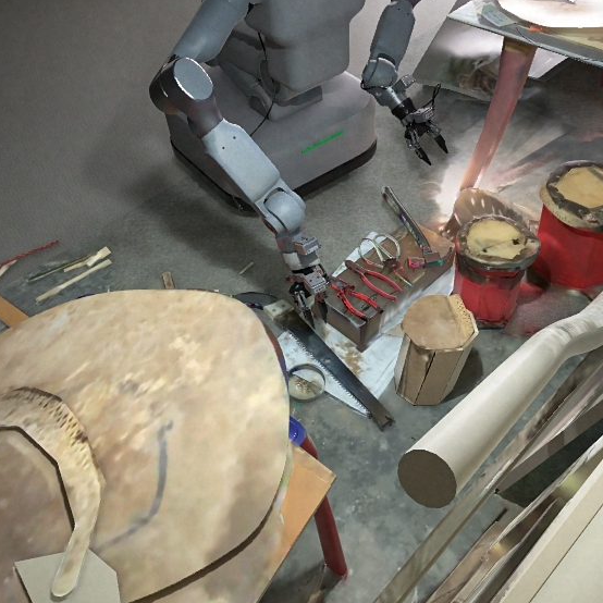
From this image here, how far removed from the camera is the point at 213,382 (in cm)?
100.9

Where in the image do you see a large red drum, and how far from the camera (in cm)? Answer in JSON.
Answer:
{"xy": [592, 217], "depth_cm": 161.8}

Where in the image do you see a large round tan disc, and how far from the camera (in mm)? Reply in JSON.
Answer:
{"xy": [186, 493], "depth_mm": 891}

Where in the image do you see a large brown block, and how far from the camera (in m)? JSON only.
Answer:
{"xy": [364, 331], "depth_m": 1.710}

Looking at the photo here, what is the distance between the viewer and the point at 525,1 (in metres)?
1.756

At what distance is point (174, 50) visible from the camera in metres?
1.433

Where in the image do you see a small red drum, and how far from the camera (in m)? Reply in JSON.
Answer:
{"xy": [478, 268], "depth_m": 1.614}

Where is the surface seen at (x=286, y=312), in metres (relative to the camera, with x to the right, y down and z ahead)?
(-0.041, 0.032, 1.840)

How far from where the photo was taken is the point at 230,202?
2090 millimetres

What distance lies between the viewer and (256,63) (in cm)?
194.1

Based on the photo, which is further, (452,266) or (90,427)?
(452,266)

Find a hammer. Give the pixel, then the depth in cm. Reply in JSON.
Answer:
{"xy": [386, 194], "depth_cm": 199.0}

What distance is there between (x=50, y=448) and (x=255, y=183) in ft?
2.466

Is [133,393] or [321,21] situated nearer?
[133,393]

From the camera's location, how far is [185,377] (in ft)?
3.349

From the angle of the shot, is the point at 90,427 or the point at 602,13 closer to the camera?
the point at 90,427

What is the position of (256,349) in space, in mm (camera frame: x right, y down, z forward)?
(-71, 76, 1043)

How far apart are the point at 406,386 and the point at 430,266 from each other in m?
0.366

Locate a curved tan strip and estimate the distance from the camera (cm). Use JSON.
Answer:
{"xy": [85, 468], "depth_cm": 91.7}

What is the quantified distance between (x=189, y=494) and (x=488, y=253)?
102.9 cm

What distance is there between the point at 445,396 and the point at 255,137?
0.937 metres

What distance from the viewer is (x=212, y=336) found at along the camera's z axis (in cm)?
106.7

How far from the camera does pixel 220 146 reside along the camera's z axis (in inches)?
56.40
